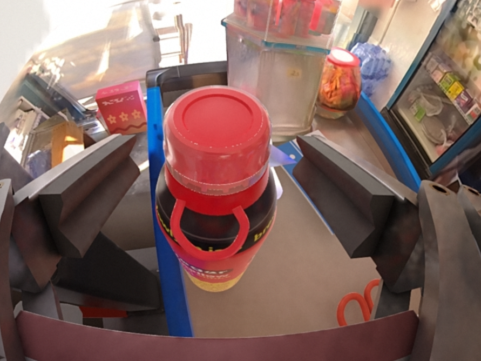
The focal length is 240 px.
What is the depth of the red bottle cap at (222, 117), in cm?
10.0
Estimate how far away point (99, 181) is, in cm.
7.5
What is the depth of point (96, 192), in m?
0.073
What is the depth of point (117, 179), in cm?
8.8
